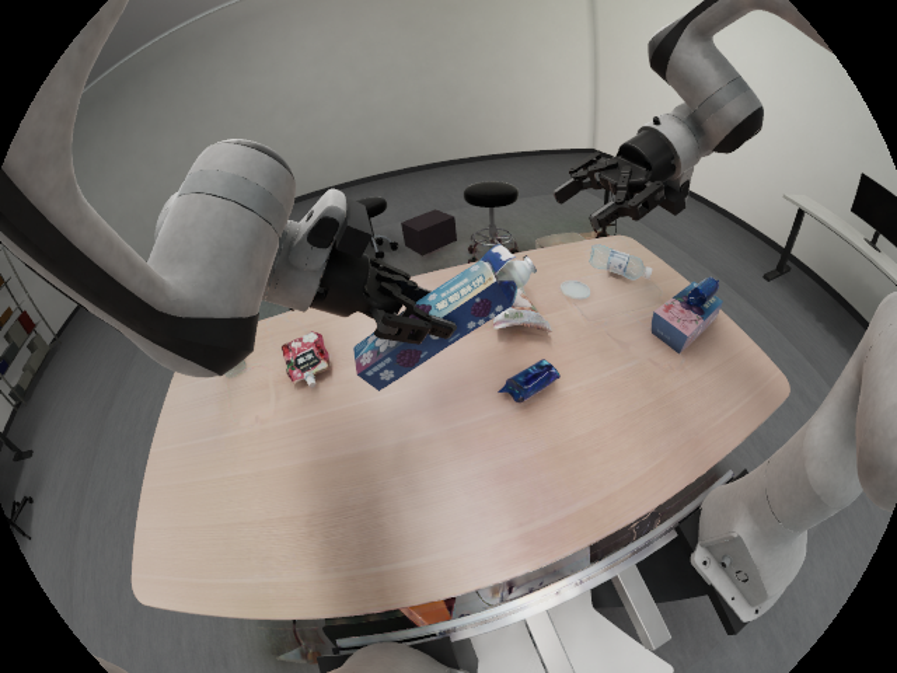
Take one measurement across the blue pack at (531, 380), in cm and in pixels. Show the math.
Actual span ≈ 8.4 cm
Edges: (510, 394), (553, 367)
Span in the image = √((553 − 510)² + (394 − 367)²) = 51 px
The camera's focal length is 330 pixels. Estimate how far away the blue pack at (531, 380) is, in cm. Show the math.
Depth = focal length × actual span / span in the image = 330 × 8.4 / 51 = 54.4 cm
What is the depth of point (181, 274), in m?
0.146
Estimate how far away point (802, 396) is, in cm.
104.9
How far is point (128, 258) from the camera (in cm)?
9.8
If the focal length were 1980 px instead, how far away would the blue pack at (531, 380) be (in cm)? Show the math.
Depth = focal length × actual span / span in the image = 1980 × 8.4 / 51 = 326.1 cm
